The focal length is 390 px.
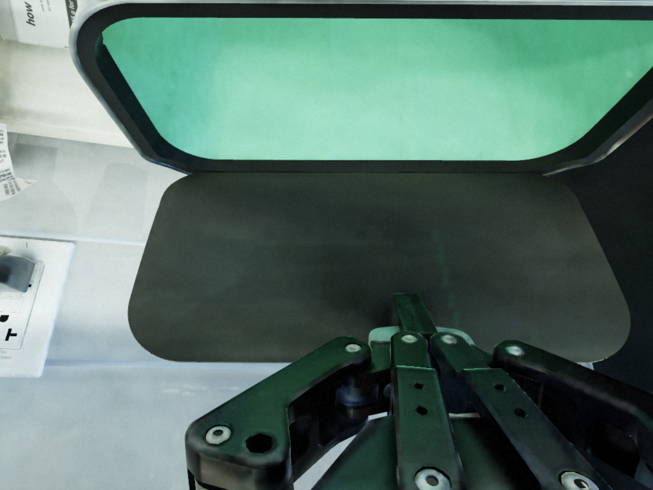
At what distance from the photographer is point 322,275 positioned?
0.629 ft

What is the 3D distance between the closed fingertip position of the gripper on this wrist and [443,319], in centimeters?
2.3

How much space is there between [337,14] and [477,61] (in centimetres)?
16.9

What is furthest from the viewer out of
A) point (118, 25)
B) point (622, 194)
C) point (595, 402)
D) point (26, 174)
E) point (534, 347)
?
point (26, 174)

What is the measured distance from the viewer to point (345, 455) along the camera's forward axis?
0.084 m

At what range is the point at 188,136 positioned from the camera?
0.228 m

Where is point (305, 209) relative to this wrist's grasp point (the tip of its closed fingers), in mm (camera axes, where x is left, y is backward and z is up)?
(45, -44, 50)

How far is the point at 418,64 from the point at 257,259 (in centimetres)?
17.0

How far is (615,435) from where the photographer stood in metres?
0.103

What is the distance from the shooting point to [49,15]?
35.1 centimetres

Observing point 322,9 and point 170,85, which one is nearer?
point 322,9

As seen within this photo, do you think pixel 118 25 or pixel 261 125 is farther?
pixel 261 125

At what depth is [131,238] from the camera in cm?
35.3

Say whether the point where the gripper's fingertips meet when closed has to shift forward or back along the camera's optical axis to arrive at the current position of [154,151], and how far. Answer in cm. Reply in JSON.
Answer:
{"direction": "forward", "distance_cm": 3.2}

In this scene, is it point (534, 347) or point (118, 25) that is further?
point (118, 25)

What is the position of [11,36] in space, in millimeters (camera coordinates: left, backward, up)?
(293, -362, 193)

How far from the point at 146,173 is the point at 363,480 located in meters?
0.371

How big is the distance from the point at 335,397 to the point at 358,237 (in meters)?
0.094

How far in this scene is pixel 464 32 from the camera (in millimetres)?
269

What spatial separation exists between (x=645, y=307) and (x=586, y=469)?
0.207 metres

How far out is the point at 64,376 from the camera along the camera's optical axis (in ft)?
0.995

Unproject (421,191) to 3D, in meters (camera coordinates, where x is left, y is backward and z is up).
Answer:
(-0.054, -0.222, 0.031)

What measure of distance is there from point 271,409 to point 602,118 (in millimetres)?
211

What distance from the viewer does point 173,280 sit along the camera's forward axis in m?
0.189

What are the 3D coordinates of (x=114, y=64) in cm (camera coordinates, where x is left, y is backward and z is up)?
(8.9, -16.4, 7.6)

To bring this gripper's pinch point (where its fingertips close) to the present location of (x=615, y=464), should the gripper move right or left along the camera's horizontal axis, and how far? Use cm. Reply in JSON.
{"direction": "right", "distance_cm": 4.2}

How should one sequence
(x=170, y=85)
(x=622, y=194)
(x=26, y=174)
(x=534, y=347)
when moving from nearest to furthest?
(x=534, y=347)
(x=170, y=85)
(x=622, y=194)
(x=26, y=174)
